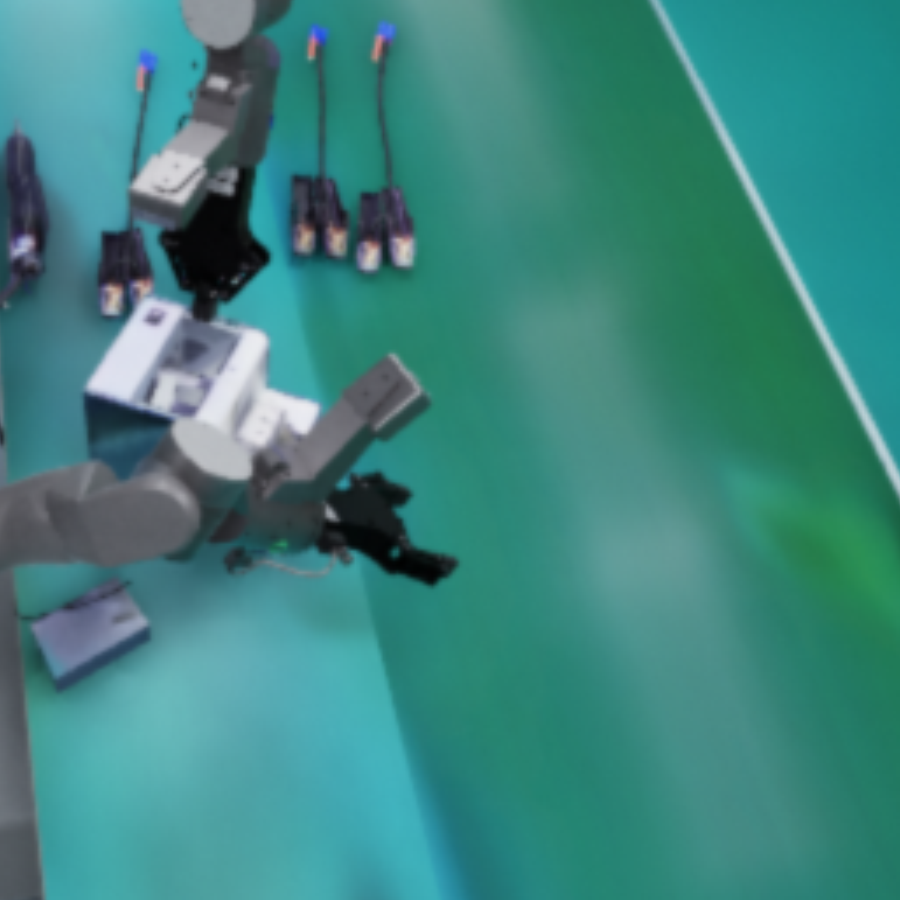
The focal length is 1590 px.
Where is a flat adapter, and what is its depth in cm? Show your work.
Pixel: (89, 625)
Endpoints: (42, 660), (136, 605)
Span in pixels = √((136 - 42)² + (660 - 605)²) = 109 px
Physical span ≈ 9.2 cm
Distance = focal length × physical span / span in pixels = 1590 × 9.2 / 109 = 134.2 cm
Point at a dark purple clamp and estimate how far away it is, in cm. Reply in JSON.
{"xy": [124, 271], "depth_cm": 159.5}
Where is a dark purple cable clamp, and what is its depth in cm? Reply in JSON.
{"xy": [393, 225], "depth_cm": 168.1}
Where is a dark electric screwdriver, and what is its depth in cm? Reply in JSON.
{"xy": [22, 264], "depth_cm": 157.5}
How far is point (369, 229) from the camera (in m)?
1.676
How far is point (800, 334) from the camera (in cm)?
161.7
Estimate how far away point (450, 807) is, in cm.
127.7
